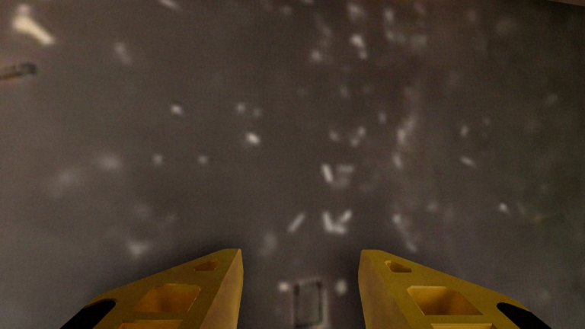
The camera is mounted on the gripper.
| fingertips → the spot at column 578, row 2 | 144 millimeters |
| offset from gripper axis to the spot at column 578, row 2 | right 108 millimeters, up 66 millimeters |
